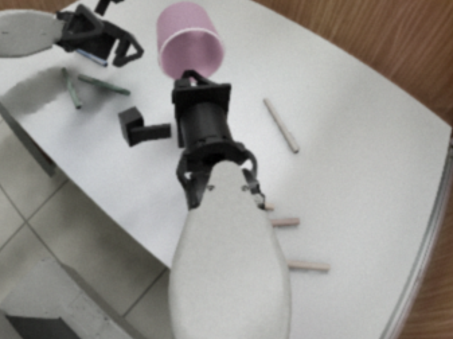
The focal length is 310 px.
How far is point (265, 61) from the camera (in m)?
0.723
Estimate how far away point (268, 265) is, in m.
0.219
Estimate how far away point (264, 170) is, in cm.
57.3
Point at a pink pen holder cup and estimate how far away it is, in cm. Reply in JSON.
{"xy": [186, 43], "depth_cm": 48.4}
